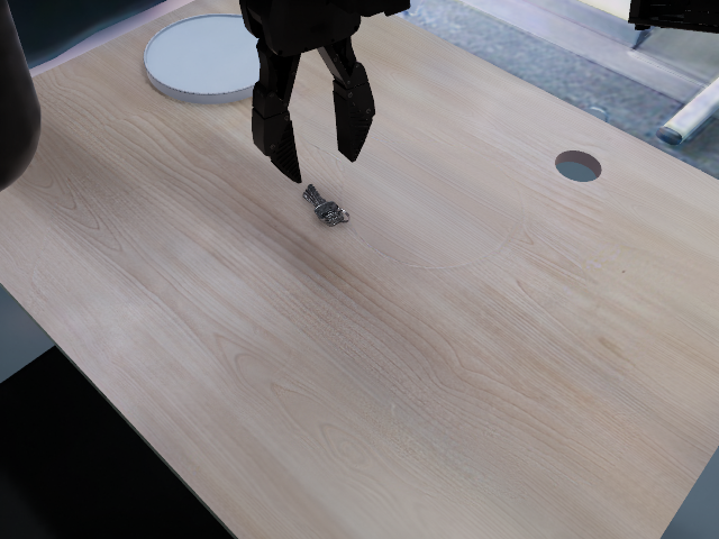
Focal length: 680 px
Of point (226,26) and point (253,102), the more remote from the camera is point (226,26).
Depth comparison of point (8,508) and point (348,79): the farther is point (8,508).
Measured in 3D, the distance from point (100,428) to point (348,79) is 55.1 cm.
